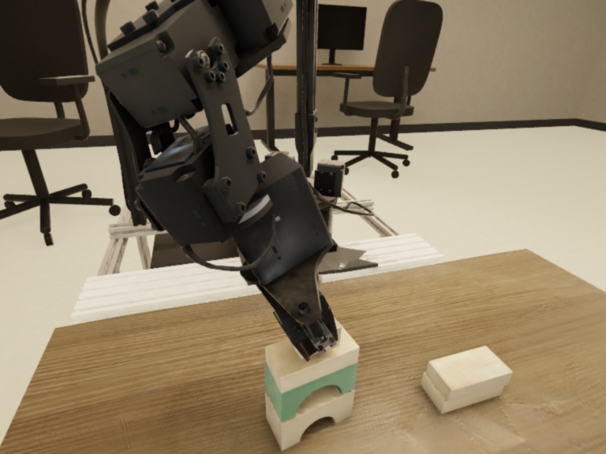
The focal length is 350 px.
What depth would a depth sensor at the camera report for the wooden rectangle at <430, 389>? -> About 11.4 inches.
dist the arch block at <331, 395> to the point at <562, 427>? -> About 7.3 inches.
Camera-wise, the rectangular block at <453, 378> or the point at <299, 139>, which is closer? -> The rectangular block at <453, 378>.
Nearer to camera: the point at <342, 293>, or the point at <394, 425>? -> The point at <394, 425>.
